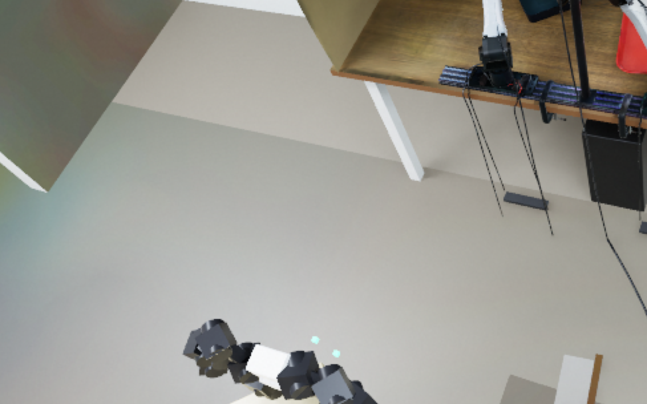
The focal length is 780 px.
Range to point (465, 27)?
a: 953 centimeters
b: 480 centimeters
c: 1891 centimeters
d: 242 centimeters

d

How much distance lies between point (265, 355) and point (340, 388), point to point?
a: 29 centimeters
b: 43 centimeters
c: 13 centimeters
d: 19 centimeters

d

How far into the scene is point (622, 161), counting from the camera?
a: 61 centimeters
b: 497 centimeters
c: 123 centimeters
d: 247 centimeters

d

does point (340, 388) exceed 220 centimeters in distance from the camera
a: Yes
b: No

b

Which is closest to the camera between point (412, 28) and point (561, 88)?
a: point (561, 88)
b: point (412, 28)

a

Point (465, 27) to point (412, 28), how far?
a: 9 centimeters
b: 5 centimeters
c: 18 centimeters

c

camera to point (265, 355) distance pls
a: 86 centimeters
b: 348 centimeters
c: 698 centimeters
d: 173 centimeters

d

Depth estimate for point (586, 8), please.
a: 561 centimeters
b: 358 centimeters
c: 229 centimeters

c

